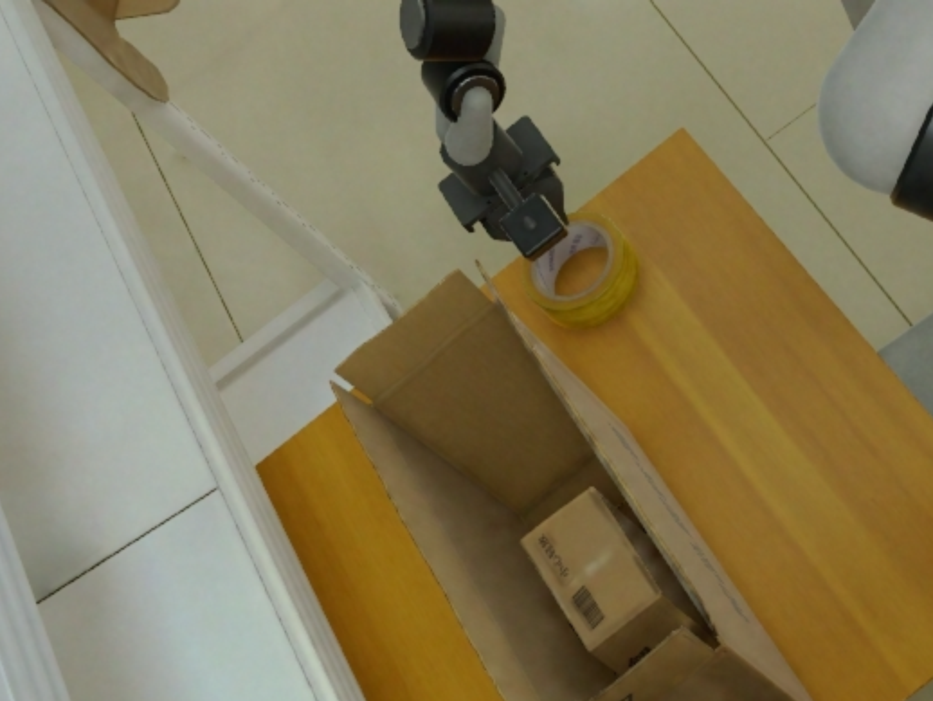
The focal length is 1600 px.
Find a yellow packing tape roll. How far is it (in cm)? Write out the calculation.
Pixel: (582, 318)
Endpoints: (544, 313), (623, 234)
Span in pixels = sqrt((623 - 544)^2 + (313 - 234)^2) = 112 px
True span: about 10.5 cm
Depth = focal length * true span / span in pixels = 1600 * 10.5 / 112 = 150.0 cm
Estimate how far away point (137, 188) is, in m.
2.645
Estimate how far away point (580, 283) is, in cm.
155.1
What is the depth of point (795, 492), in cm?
138.0
